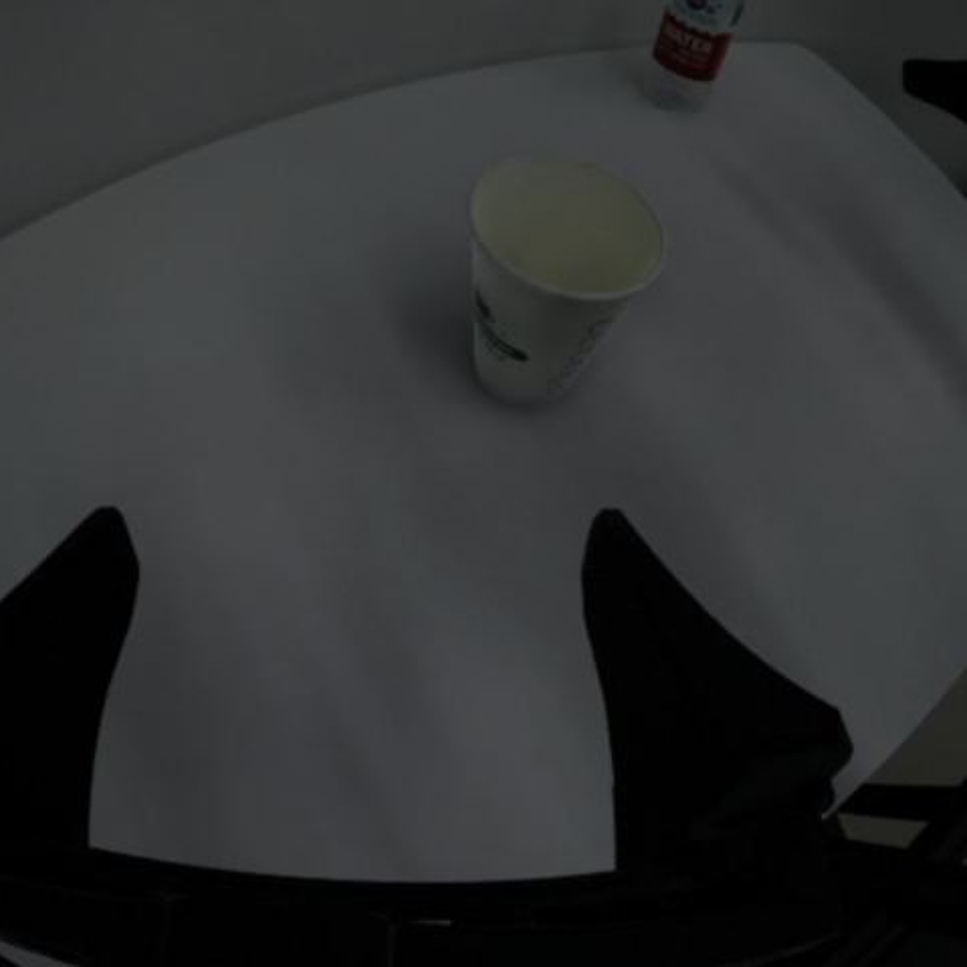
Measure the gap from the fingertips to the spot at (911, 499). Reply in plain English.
39.4 centimetres.
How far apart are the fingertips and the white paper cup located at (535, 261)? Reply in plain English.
I estimate 23.3 centimetres.
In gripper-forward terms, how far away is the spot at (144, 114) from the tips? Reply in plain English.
38.2 centimetres forward.
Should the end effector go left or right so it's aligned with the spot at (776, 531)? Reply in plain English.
For the spot at (776, 531), it's right.
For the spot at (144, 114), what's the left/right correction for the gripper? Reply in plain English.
18.5 centimetres left, approximately.
